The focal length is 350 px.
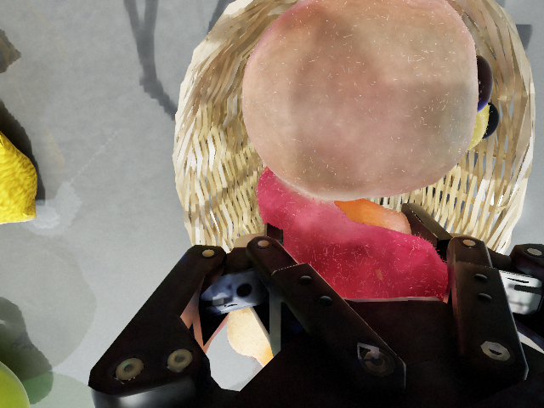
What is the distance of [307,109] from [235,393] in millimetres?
76

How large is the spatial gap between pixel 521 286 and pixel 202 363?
0.339 feet

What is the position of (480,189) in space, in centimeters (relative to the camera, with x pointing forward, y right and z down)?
(17.6, 10.5, -0.7)

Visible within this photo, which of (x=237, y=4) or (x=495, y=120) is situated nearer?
(x=237, y=4)

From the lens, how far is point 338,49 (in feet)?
0.33

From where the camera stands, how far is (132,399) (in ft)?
0.23

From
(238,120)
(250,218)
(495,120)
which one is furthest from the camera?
(250,218)

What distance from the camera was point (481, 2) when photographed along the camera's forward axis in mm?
118

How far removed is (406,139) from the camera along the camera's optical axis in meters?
0.10

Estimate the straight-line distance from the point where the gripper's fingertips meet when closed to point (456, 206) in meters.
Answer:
0.07

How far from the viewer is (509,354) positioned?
0.230 ft

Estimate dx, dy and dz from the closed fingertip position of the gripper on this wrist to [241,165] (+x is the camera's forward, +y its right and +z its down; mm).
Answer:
(23, -49, -27)

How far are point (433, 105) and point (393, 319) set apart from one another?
6.0cm

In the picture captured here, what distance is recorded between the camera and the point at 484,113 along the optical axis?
0.464ft

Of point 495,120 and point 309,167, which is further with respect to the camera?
point 495,120

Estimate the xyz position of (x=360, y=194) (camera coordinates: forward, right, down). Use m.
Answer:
(0.116, 0.029, -0.003)

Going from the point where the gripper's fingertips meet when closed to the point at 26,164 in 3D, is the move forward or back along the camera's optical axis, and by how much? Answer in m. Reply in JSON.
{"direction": "forward", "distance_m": 0.045}

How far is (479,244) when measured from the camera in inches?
4.71

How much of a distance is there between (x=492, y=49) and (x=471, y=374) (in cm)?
11.7

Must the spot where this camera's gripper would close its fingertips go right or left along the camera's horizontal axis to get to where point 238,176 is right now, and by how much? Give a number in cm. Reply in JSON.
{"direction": "left", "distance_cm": 5.2}

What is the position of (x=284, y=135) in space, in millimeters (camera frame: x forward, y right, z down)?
(111, 4, -21)

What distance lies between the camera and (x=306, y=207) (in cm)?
13.3

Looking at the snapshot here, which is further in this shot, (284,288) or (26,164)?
(26,164)

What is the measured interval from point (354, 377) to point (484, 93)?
10.1cm

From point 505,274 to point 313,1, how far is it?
0.351 ft

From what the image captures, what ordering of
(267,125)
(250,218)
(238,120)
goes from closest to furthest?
1. (267,125)
2. (238,120)
3. (250,218)

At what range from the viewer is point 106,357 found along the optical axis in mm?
75
